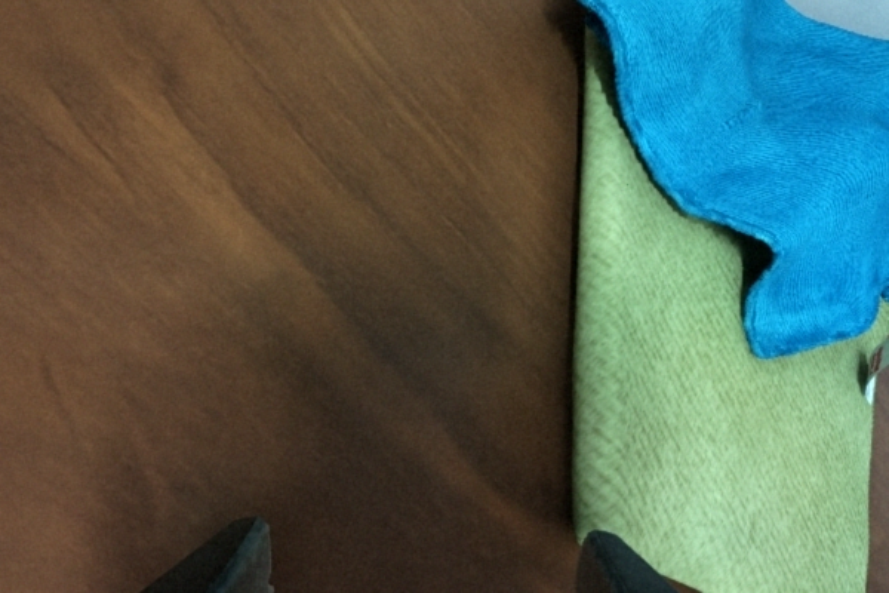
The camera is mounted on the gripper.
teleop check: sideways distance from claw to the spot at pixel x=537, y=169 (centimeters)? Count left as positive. -3.3
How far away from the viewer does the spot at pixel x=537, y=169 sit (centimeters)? 22.6
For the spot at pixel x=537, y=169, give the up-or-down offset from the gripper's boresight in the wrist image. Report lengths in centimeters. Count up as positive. 1.7
